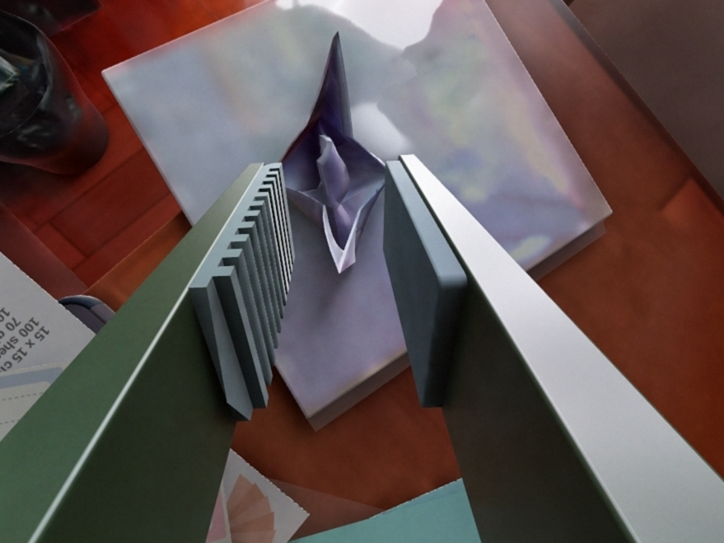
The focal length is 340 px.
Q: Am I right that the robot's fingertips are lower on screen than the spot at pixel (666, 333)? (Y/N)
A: N.
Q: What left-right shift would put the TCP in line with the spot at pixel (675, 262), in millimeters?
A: 168 millimeters right.
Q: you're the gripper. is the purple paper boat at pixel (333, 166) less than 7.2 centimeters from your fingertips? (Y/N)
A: Y.
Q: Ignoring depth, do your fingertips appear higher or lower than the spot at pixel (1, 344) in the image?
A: Higher.
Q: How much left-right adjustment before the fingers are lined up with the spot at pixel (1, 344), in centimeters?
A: 11 centimeters left.
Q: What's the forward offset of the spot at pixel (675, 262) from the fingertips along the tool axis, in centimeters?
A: 7 centimeters.
